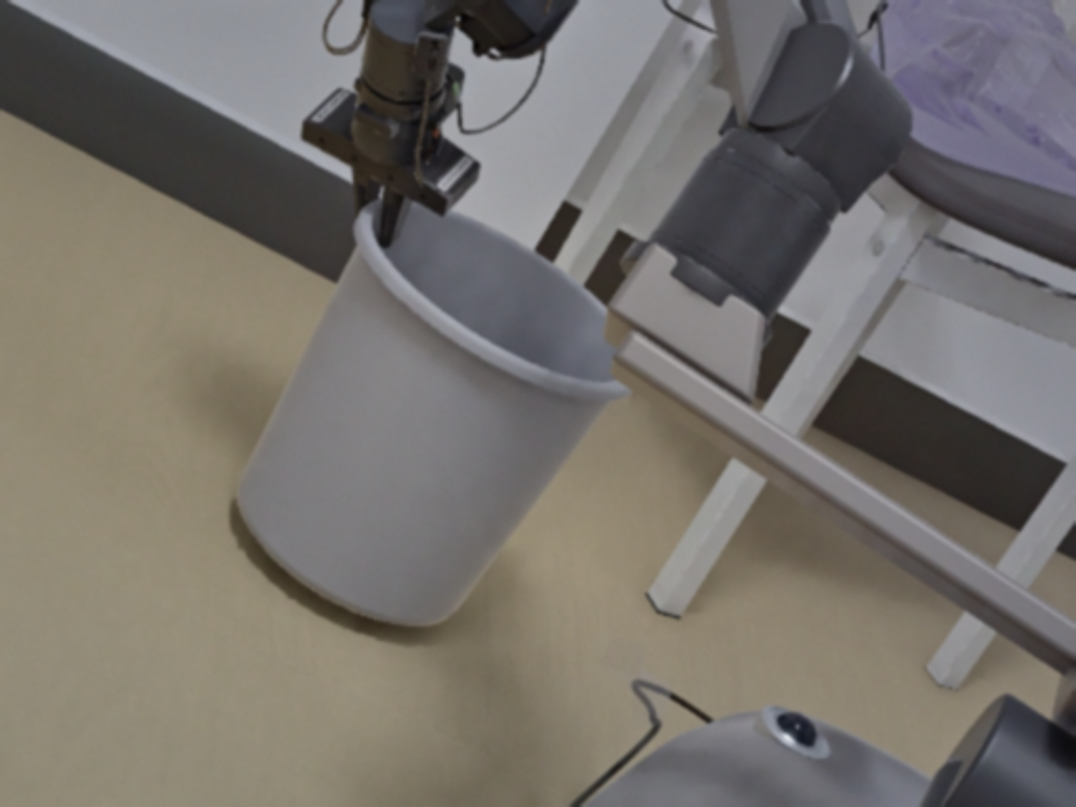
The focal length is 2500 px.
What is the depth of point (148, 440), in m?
1.864
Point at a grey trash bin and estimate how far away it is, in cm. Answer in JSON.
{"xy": [404, 501], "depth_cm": 171.8}
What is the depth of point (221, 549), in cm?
177.9
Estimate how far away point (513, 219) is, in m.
2.327
